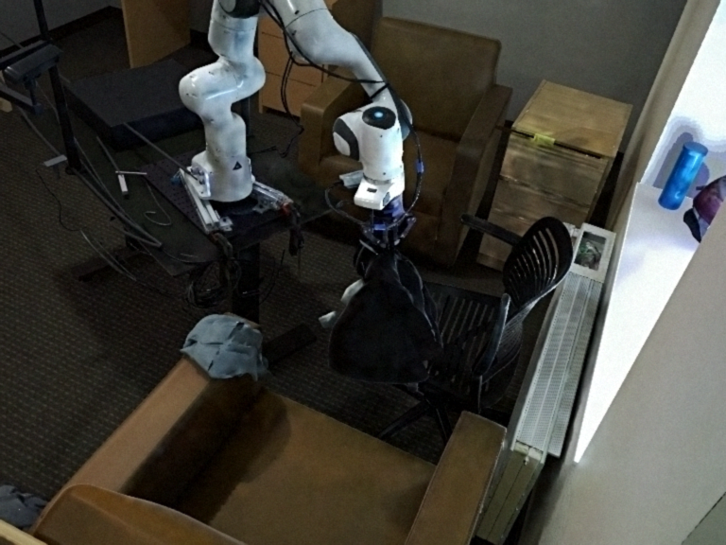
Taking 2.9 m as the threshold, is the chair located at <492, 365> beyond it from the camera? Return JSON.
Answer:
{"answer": false}
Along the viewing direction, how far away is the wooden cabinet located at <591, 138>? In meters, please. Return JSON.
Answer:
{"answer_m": 2.59}
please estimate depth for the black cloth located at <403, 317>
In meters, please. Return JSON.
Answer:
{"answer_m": 1.56}
